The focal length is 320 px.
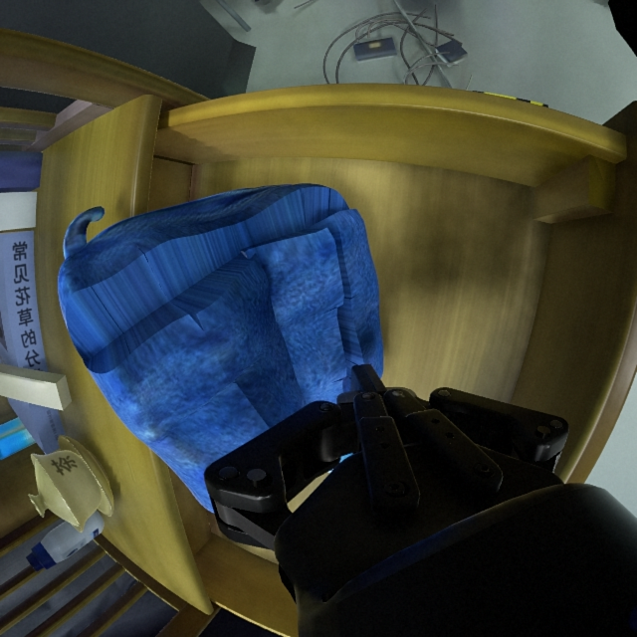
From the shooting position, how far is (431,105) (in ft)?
0.345

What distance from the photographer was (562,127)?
0.281ft

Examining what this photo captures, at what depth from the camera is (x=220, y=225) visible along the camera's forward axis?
15.0 cm

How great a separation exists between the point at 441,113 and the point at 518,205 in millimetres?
120

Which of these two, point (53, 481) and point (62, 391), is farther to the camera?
point (62, 391)

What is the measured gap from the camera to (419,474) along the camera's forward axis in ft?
0.257

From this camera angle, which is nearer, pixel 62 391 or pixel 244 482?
pixel 244 482

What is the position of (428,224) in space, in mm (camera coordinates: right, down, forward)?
(80, -69, 214)

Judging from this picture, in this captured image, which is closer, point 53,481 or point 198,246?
point 198,246

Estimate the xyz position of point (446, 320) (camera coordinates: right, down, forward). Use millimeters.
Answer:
(96, 2, 225)

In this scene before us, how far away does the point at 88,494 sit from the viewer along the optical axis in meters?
0.213

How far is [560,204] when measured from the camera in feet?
0.427

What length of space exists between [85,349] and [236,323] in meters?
0.073

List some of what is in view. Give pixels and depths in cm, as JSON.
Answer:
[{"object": "slim white carton", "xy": [25, 389], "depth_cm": 21.3}, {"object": "cream crockery", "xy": [42, 502], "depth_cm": 18.3}]

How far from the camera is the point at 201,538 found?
382 mm

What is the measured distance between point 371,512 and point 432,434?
33mm

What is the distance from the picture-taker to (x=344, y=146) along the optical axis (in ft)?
0.625

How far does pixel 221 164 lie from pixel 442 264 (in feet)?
0.712
